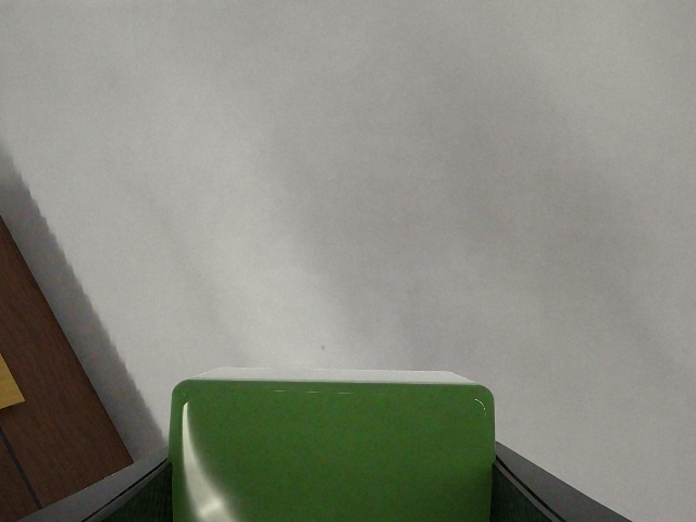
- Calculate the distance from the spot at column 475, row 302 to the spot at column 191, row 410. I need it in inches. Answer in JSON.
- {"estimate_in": 7.3}
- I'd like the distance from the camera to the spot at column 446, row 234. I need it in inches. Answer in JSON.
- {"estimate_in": 9.3}
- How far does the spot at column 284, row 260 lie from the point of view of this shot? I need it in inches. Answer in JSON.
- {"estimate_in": 9.4}
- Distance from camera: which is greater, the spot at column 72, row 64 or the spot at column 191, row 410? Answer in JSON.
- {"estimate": "spot at column 72, row 64"}
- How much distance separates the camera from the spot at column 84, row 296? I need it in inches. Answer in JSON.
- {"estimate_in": 9.7}
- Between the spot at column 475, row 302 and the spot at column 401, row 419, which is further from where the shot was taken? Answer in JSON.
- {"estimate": "spot at column 475, row 302"}
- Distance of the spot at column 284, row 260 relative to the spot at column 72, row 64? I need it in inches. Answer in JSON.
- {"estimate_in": 6.3}
